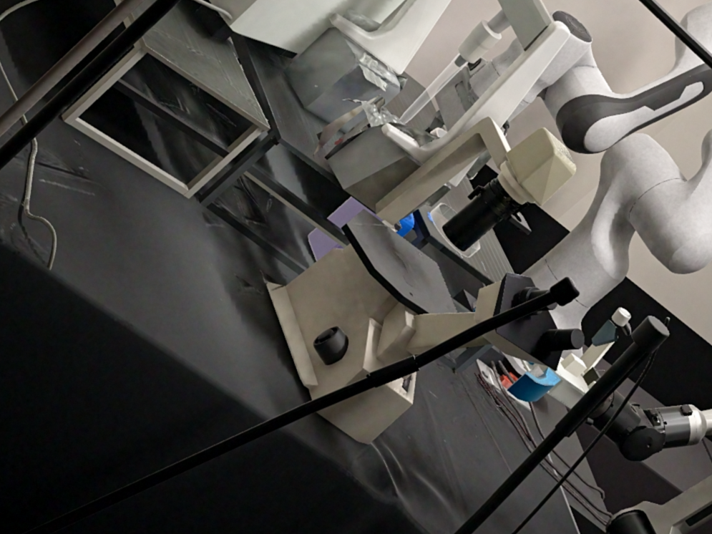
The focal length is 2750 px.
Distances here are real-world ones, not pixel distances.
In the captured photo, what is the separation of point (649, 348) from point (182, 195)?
0.722m

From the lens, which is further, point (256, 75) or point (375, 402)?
point (256, 75)

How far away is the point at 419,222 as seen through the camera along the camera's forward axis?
4028 mm

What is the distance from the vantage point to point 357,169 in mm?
3802

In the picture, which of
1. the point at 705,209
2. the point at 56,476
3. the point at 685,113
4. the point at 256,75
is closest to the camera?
the point at 56,476

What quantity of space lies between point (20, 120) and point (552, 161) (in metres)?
0.689

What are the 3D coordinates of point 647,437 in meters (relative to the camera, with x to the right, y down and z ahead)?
(0.399, 0.234, 3.770)

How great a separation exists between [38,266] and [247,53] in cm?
78.4

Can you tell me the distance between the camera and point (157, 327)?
3374 mm

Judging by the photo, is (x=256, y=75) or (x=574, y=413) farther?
(x=256, y=75)

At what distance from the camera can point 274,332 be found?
3.690 metres

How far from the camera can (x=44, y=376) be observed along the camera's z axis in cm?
331.9

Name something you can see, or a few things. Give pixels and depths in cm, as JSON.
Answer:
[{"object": "beige microscope", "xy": [360, 317], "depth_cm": 363.9}, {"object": "white pipette", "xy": [488, 30], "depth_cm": 384.0}, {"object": "grey box", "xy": [351, 51], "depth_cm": 391.4}]

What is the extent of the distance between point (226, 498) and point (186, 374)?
8.74 inches

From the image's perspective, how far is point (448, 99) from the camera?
164.42 inches

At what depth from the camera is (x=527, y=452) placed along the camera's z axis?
13.806 feet

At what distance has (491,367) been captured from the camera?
433.8 cm

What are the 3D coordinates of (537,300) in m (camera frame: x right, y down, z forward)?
(0.218, 0.040, 3.321)
